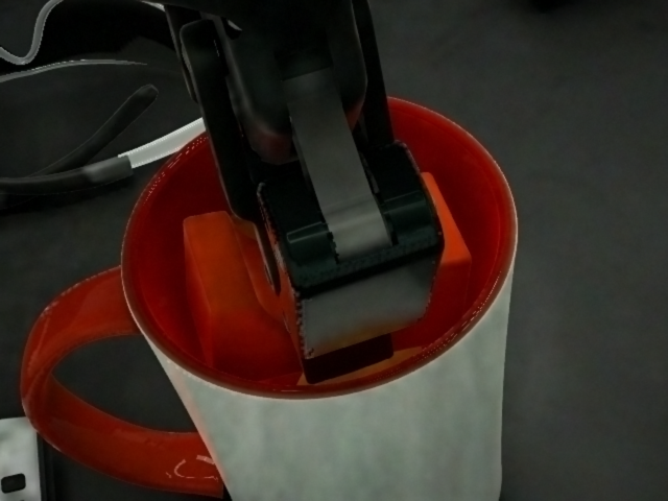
Depth to the spot at pixel 266,139, please. A rough figure will do.

27 cm

Could you estimate how far the spot at pixel 392,195 is from the camera? A rough figure will do.

26 cm

Is the spot at pixel 152,314 or is the spot at pixel 344,148 the farther one from the camera?

The spot at pixel 152,314

Estimate the camera's range to the spot at pixel 305,486. A rough figure will do.

35 cm

camera to the spot at pixel 385,442 distance pls
A rough figure will do.

34 cm

The spot at pixel 385,442 to the spot at pixel 392,195, how far? A rough figure will do.

10 cm

How far away from the viewer does the spot at pixel 333,365 sit? A rough figure will do.

35 cm

